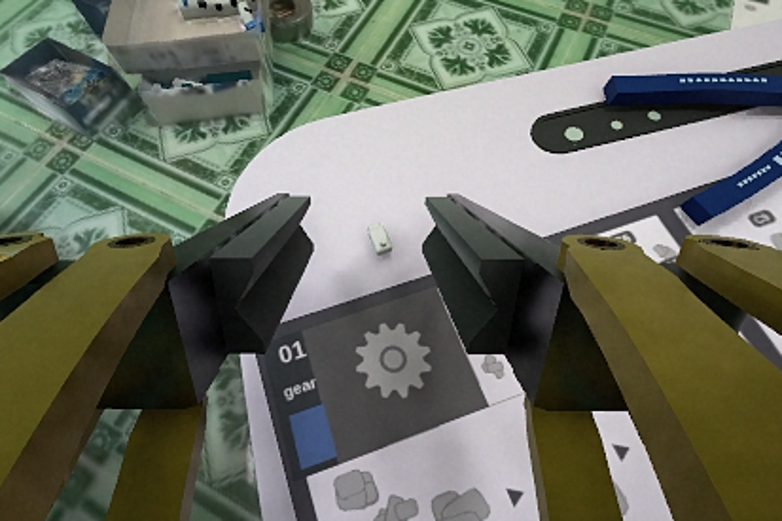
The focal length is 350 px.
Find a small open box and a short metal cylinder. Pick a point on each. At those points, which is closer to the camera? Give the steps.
Small open box: pixel (106, 101), depth ≈ 49.7 cm
Short metal cylinder: pixel (284, 6), depth ≈ 59.1 cm
Comparison: 49.7 < 59.1
Answer: small open box
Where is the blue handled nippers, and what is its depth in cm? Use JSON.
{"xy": [659, 89], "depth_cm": 16.9}
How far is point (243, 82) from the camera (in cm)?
47.0
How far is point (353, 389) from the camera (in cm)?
13.0
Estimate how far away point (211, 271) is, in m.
0.062
